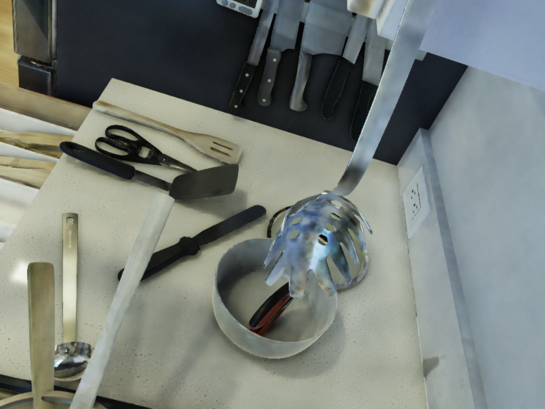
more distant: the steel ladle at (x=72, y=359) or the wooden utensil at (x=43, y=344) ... the steel ladle
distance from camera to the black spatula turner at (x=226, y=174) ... 88 cm
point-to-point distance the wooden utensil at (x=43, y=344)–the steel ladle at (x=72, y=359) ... 12 cm
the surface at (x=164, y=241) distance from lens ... 81 cm
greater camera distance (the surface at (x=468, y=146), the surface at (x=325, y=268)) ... the surface at (x=468, y=146)
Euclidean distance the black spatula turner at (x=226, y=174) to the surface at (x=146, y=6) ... 36 cm
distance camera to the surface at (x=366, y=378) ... 74 cm
